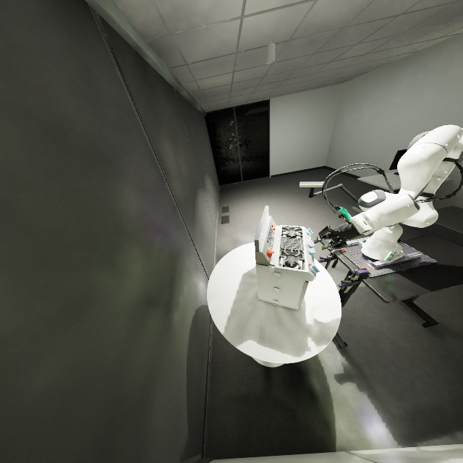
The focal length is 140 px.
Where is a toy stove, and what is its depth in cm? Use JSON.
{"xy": [286, 272], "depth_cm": 68.3}
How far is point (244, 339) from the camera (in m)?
0.773
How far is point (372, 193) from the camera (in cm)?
58.3
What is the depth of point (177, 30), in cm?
113.7
